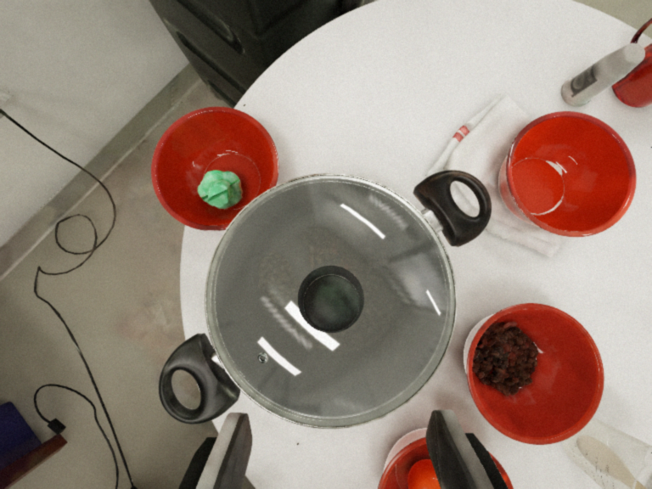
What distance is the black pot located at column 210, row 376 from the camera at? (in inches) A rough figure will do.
Maybe 9 inches.
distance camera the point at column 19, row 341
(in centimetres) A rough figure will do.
The camera is 105 centimetres from the point at column 19, row 341.
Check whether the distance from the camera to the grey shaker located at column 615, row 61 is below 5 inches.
no
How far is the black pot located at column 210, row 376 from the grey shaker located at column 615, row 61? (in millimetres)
roughly 616 millimetres
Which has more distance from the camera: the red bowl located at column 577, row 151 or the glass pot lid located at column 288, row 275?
Probably the red bowl.
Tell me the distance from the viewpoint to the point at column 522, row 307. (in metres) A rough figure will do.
Somewhere near 0.29 metres.
